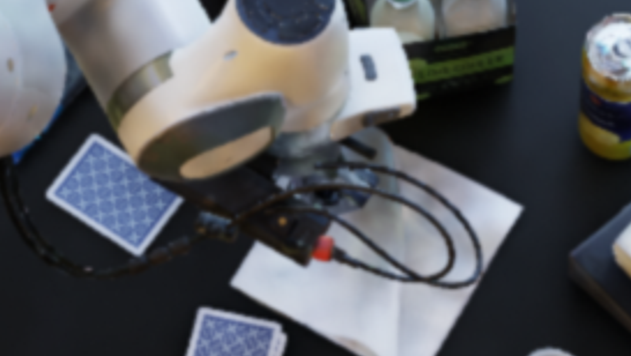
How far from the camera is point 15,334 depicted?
14.716ft

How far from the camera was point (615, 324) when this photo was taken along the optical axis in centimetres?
448.0

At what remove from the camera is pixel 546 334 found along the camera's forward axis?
4.478 m

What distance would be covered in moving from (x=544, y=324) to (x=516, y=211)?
0.093 m

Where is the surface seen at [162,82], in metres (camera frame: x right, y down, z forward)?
(-0.106, -0.066, 4.160)

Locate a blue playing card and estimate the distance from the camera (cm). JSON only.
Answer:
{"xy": [139, 213], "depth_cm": 452.1}

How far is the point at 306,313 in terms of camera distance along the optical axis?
448.4cm

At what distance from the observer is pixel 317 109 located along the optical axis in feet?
13.900

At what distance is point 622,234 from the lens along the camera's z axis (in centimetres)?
442.2

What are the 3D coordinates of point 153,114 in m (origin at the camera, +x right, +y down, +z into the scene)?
(-0.112, -0.044, 4.158)

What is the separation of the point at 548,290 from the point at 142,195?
316 mm

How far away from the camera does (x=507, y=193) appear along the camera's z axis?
4524mm

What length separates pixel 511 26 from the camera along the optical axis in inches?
175.64
